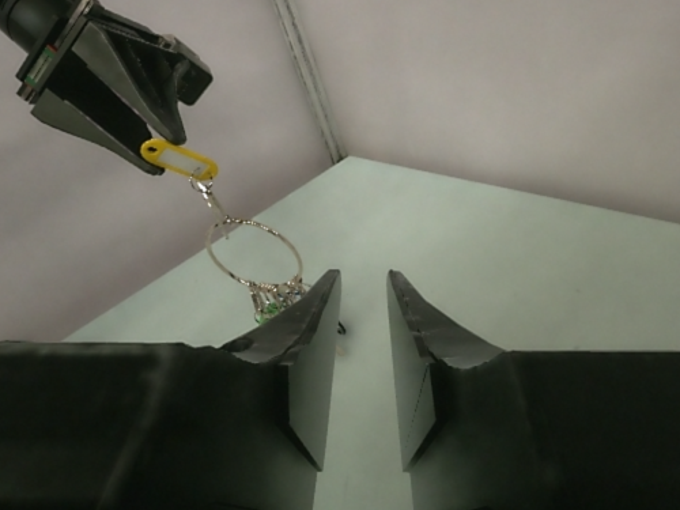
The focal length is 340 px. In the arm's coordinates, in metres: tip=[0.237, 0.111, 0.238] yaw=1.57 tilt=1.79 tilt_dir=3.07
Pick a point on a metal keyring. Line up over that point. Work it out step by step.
Metal keyring: pixel (275, 290)
Spot straight below the gripper: (438, 457)
Error right in the image ≈ -0.115 m
Error up in the image ≈ 0.113 m
Image right, in the arm's axes = (cos(yaw), sin(yaw)) = (cos(1.57), sin(1.57)) = (0.001, 1.000)
Image up, in the arm's axes = (-sin(yaw), cos(yaw)) = (-1.000, 0.001)
Move = error right × image right + error up × image up = -0.115 × (0.001, 1.000) + 0.113 × (-1.000, 0.001) = (-0.113, -0.115) m
Target = tip + move = (0.237, 0.111) + (-0.113, -0.115) = (0.124, -0.004) m
Distance to move = √((-0.113)² + (-0.115)²) = 0.161 m
Already lined up (within 0.02 m)? 0.161 ≥ 0.02, so no
